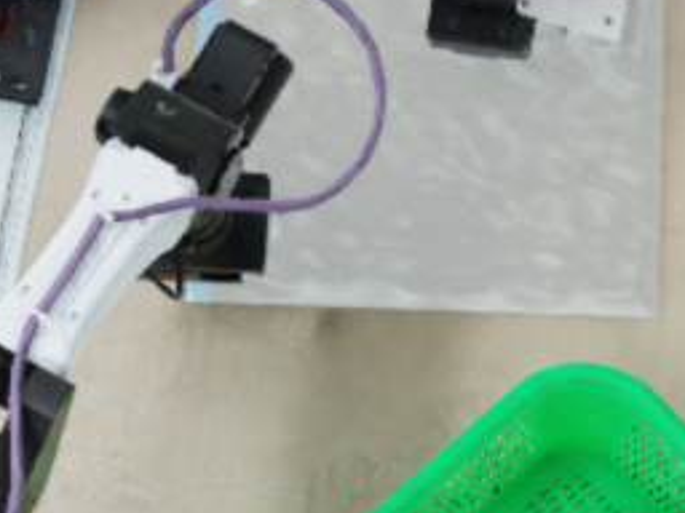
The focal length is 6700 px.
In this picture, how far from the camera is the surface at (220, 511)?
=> It's roughly 428 cm from the lens.
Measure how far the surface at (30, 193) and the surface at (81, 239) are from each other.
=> ~40 cm
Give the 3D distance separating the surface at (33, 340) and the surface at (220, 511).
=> It's about 40 cm.
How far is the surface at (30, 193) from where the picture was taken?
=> Somewhere near 434 cm.
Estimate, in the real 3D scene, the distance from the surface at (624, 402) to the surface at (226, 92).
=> Just about 34 cm.
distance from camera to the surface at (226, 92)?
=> Close to 409 cm.
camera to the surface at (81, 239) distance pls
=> The surface at (81, 239) sits about 395 cm away.
